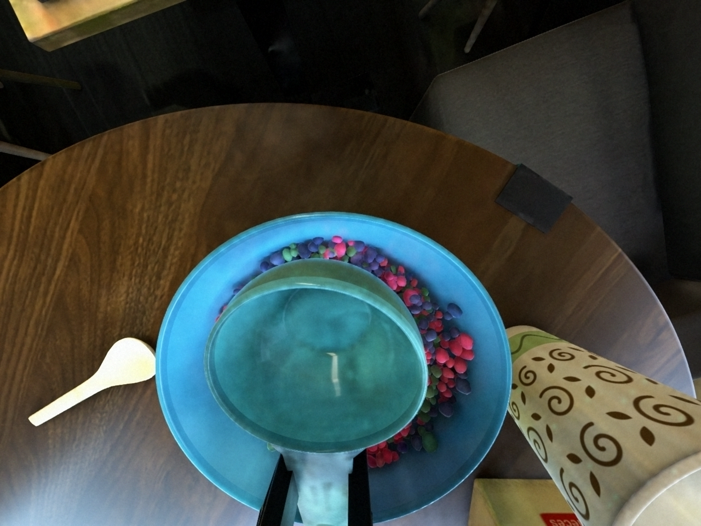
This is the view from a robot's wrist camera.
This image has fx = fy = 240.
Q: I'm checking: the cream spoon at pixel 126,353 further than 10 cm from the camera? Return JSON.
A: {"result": true}
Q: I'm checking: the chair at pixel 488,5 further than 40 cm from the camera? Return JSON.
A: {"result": true}
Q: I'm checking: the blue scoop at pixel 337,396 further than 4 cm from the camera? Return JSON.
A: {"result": true}
